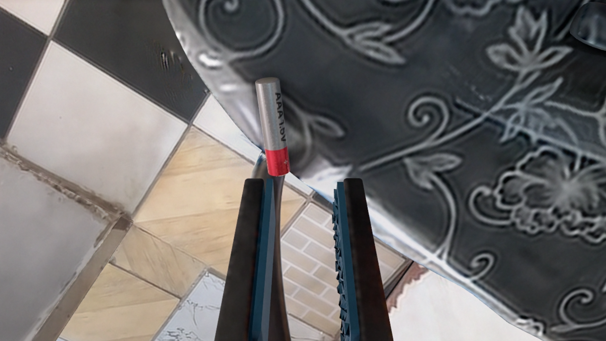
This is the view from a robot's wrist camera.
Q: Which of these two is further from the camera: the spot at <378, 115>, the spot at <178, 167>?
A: spot at <178, 167>
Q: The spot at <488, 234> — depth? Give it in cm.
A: 22.2
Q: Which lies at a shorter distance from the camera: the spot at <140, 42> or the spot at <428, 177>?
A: spot at <428, 177>
